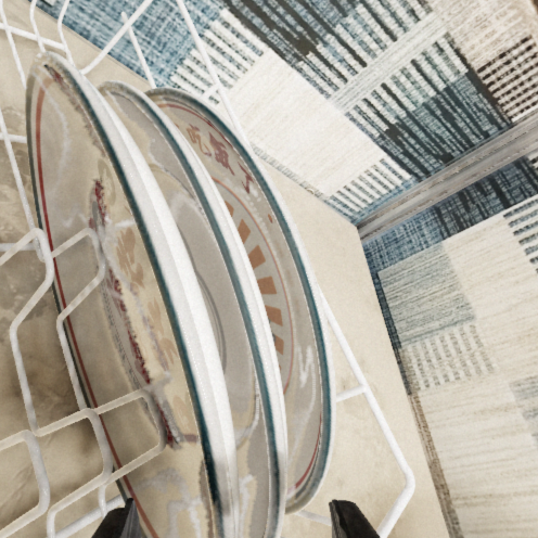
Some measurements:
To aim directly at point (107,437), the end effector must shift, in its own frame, down.
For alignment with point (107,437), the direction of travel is left.
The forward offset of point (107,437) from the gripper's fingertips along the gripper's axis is 0.113 metres.
